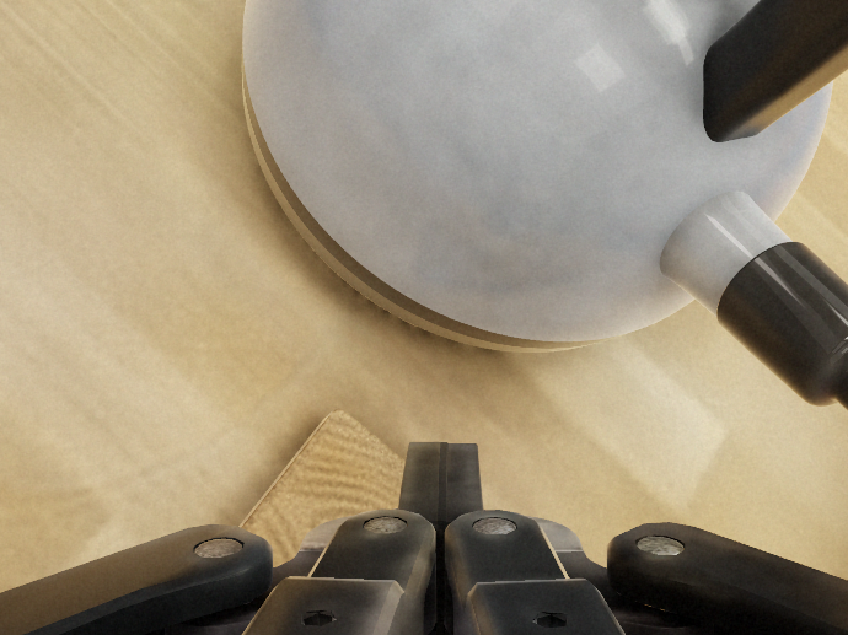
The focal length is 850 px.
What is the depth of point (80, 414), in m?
0.166
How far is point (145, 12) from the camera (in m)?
0.206
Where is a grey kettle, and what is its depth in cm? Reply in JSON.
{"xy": [519, 118], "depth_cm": 14.5}
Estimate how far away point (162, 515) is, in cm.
16.4
